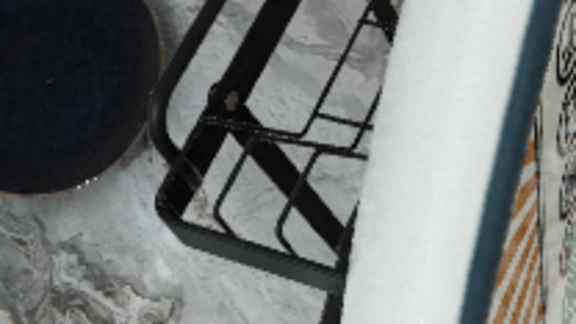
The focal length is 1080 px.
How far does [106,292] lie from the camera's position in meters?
0.67

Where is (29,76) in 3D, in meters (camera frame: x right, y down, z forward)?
(-0.177, -0.059, 0.776)

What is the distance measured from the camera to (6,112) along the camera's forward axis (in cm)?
76.6

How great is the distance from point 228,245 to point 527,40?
301 millimetres

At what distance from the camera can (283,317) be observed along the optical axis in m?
0.62

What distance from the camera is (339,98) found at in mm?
685

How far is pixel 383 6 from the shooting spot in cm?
48.5

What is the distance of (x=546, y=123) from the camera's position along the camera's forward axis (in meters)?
0.14

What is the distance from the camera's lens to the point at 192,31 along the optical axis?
36.5cm

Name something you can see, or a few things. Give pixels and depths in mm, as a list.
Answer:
- dark plate [56,62]: 774 mm

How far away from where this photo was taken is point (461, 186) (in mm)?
57

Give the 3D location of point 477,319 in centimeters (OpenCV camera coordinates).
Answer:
(1.0, 0.9, 5.8)
